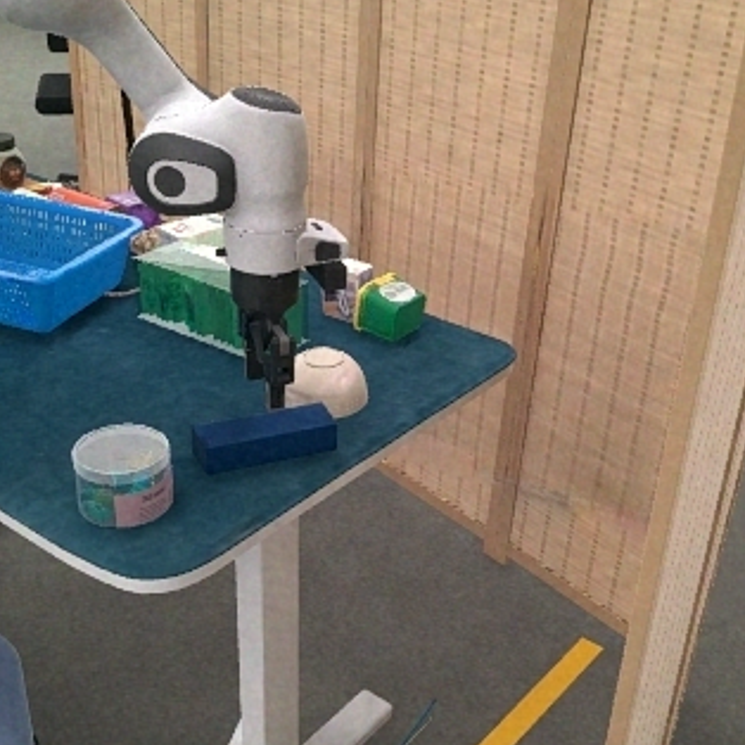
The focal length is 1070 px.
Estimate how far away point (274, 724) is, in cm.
163.6
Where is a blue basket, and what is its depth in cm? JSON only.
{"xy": [51, 302], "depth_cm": 148.3}
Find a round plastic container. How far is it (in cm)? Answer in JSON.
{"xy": [100, 501], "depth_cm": 111.3}
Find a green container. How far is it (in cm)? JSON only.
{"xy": [392, 300], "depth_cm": 151.9}
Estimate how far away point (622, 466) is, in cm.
201.5
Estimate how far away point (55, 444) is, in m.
1.26
